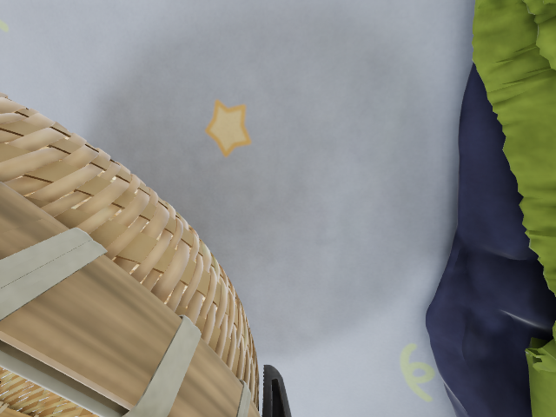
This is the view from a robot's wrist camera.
estimated depth of the point at x=530, y=259	10.8 cm
range delta the point at x=513, y=377 minus the point at x=57, y=262	10.2 cm
distant one of the point at x=506, y=82, the point at x=393, y=336	the point at x=393, y=336
closer one (the point at x=471, y=117, the point at x=547, y=76)	the point at x=547, y=76
d(the point at x=547, y=76, the point at x=506, y=82)	1.2 cm
